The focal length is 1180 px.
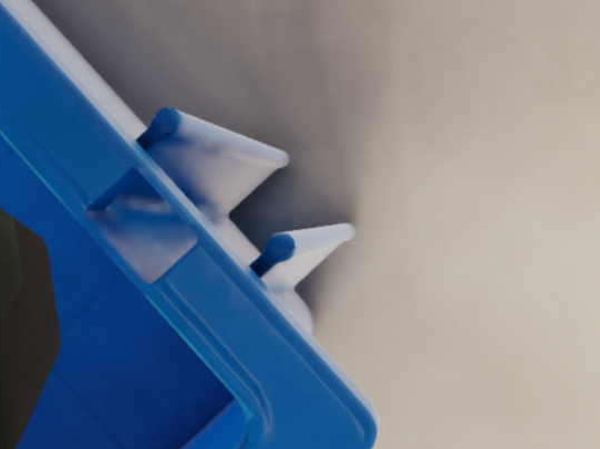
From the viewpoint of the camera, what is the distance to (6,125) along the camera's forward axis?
0.133m

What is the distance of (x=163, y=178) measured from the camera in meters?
0.134

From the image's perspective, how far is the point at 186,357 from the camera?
0.792ft

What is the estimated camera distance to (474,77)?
23.8 centimetres

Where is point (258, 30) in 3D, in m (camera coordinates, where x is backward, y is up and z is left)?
(-0.243, 0.040, 0.009)

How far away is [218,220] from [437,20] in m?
0.061

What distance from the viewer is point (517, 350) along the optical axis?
23.8 cm

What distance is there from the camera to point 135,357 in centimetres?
24.3

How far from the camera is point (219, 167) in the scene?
7.42 inches

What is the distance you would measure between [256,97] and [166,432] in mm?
69

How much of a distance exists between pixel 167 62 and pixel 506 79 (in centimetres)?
7.0

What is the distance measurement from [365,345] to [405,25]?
6.6 centimetres

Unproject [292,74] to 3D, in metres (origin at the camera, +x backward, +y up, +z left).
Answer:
(-0.242, 0.031, 0.001)

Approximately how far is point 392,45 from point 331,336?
60mm

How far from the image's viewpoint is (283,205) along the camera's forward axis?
243 millimetres

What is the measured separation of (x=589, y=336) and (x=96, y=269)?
10.0 centimetres

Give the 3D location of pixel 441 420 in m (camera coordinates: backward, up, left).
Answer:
(-0.240, -0.039, -0.028)

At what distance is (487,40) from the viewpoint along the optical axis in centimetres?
23.8
